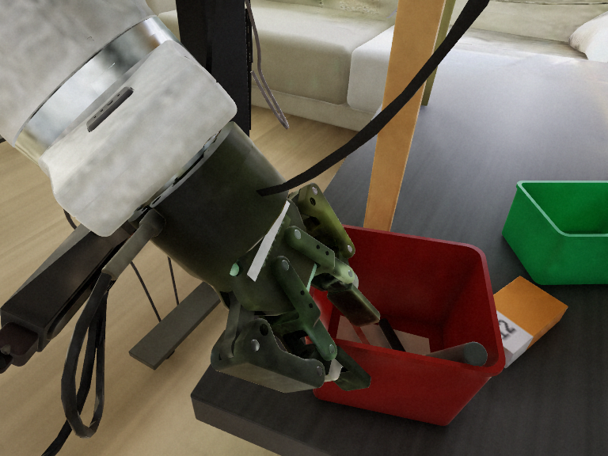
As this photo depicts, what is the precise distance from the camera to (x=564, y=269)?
1.468ft

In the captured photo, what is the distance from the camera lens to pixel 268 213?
208 mm

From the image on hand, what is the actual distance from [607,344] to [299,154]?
127.6 cm

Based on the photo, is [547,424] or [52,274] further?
[547,424]

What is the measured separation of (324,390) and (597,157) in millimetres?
658

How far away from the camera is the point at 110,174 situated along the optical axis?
0.425 ft

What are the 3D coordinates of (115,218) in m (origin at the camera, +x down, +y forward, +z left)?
(-0.003, 0.135, 0.060)

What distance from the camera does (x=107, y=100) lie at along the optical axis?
161 mm

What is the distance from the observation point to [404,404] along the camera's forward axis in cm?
32.2

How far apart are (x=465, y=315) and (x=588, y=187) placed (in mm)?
278

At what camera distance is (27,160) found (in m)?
1.488

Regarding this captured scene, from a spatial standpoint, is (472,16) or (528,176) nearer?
(472,16)

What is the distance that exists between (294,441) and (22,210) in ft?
4.126

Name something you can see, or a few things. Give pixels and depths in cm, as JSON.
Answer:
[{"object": "black rod", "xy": [391, 335], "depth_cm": 38.6}]

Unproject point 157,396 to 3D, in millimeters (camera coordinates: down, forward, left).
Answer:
(318, 800, 278)

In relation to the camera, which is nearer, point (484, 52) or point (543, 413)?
point (543, 413)

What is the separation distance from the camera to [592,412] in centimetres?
35.0

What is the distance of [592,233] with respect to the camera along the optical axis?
1.768ft
